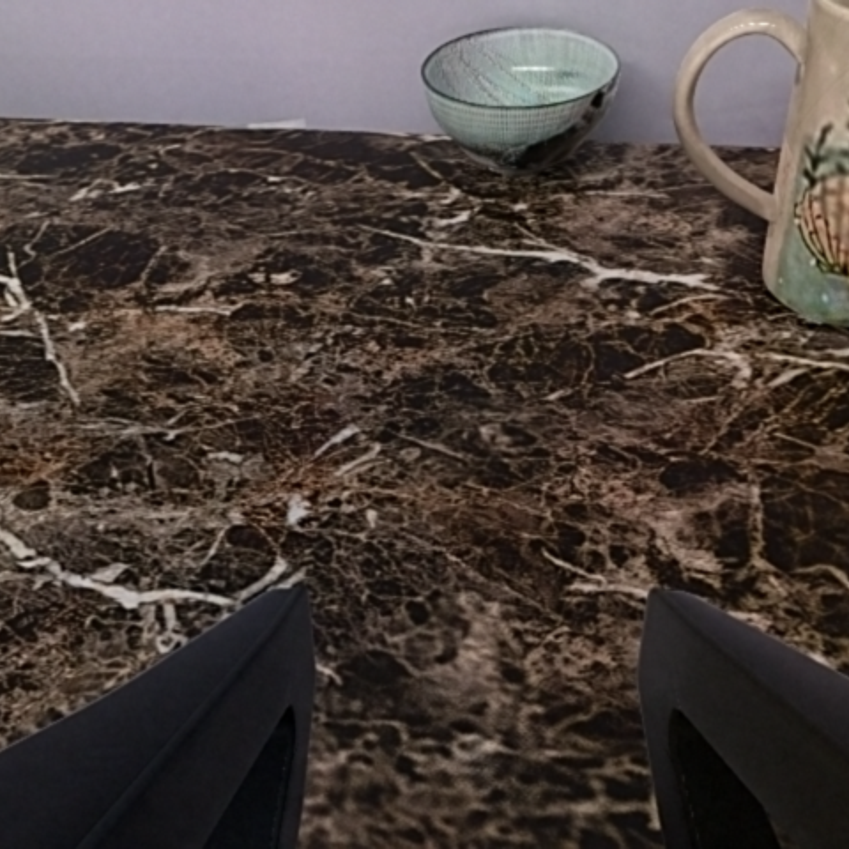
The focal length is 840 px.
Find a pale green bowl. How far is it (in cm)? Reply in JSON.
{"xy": [556, 78], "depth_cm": 53.4}
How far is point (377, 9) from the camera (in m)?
0.553
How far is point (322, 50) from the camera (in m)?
0.580
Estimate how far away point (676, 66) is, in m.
0.538
